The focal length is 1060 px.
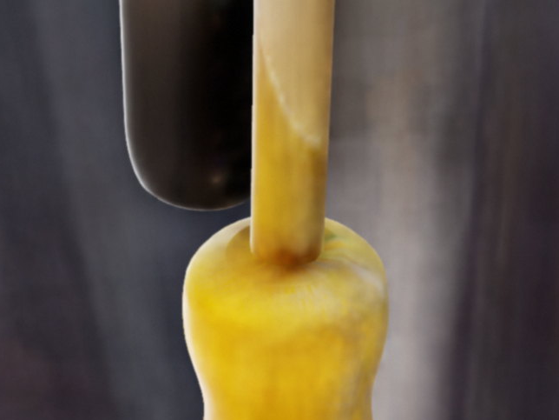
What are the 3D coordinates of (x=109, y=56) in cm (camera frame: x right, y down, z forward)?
(-2.2, -2.0, 13.4)

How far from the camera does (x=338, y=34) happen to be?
11.5cm

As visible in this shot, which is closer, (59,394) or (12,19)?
(12,19)

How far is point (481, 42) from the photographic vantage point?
10.4cm

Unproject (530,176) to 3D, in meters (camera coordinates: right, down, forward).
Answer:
(0.026, -0.003, 0.108)

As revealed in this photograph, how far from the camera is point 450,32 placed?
0.106 metres

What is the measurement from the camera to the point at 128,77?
111mm

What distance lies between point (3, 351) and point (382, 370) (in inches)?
2.78

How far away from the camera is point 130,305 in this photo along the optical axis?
6.28 inches

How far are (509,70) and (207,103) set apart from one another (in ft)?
0.099

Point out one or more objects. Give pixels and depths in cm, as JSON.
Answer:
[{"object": "yellow screwdriver", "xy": [310, 315], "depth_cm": 7.7}]

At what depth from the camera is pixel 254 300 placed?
7.7cm

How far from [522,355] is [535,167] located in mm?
25

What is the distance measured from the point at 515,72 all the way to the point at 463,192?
0.056 ft

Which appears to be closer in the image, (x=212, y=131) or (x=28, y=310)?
(x=212, y=131)

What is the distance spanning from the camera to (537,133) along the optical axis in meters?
0.105

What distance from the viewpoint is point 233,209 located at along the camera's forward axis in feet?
0.455
